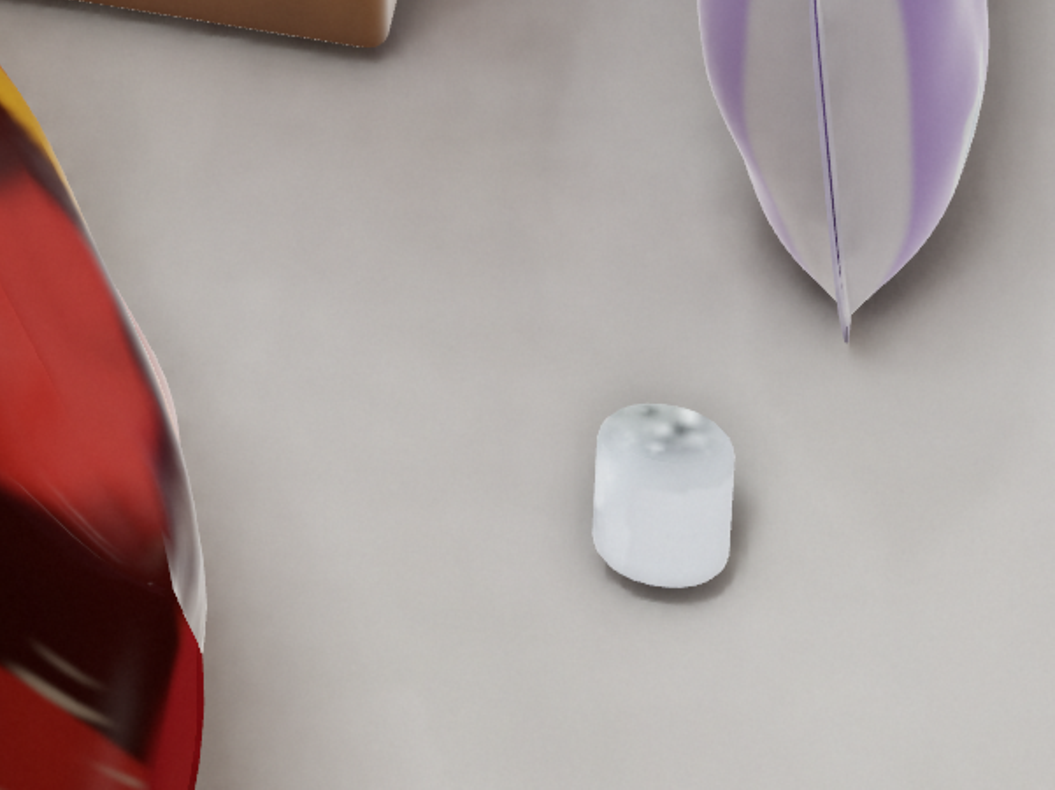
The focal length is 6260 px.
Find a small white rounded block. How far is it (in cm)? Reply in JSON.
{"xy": [639, 452], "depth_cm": 93.2}
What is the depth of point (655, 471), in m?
0.931
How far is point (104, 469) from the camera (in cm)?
83.0
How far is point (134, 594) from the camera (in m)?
0.820
